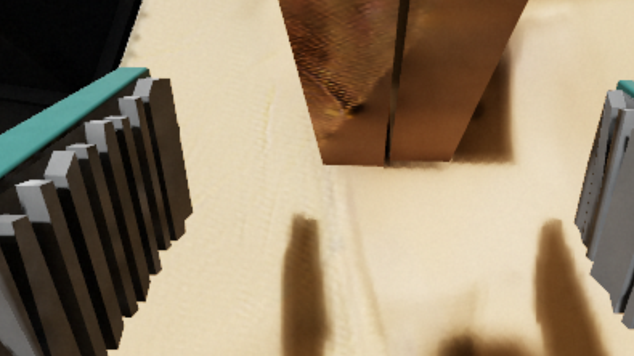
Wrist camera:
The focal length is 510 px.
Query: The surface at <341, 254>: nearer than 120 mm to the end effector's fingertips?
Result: yes
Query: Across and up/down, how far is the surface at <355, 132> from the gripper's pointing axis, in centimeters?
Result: 0.7 cm left; 1.9 cm down
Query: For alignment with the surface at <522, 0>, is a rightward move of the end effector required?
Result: yes
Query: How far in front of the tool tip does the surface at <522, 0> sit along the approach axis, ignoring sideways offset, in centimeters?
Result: 1.4 cm
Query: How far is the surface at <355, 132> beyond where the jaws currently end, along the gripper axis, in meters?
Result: 0.051 m
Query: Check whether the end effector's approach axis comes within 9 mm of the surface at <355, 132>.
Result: no
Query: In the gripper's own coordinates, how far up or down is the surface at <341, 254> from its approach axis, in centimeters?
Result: 5.8 cm down
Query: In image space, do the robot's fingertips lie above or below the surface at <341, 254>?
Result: above
